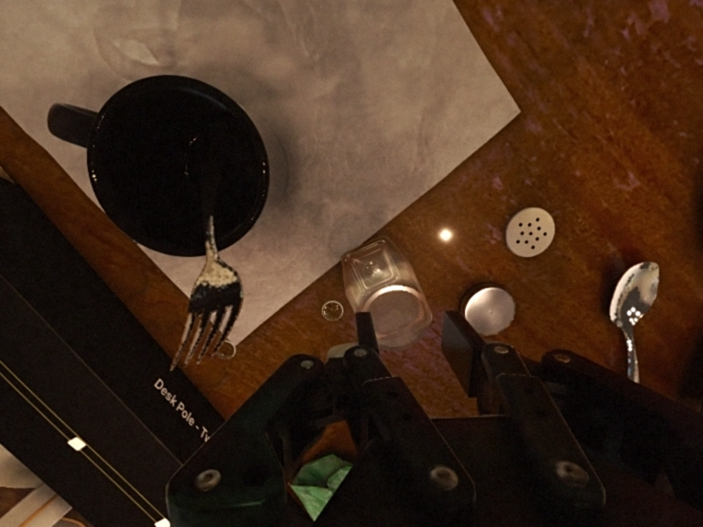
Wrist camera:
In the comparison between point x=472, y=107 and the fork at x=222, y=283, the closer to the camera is the fork at x=222, y=283.
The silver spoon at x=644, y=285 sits 29 cm from the camera.
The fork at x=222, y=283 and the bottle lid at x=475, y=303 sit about 20 cm from each other.
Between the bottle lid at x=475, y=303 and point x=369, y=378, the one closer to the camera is point x=369, y=378.
